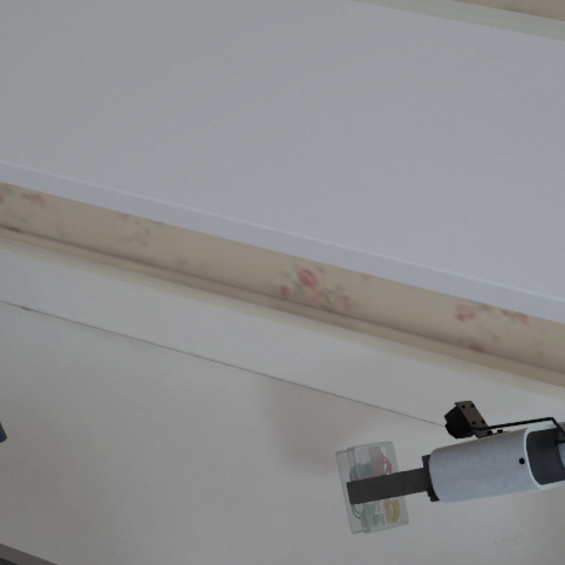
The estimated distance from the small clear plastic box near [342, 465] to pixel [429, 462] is 0.123 metres.
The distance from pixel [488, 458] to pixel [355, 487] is 0.156 metres.
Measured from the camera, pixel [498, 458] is 1.170 metres away.
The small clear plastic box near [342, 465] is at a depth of 1.312 metres.
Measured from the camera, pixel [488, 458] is 1.176 metres away.
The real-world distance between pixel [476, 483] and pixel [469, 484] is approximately 0.006 metres.
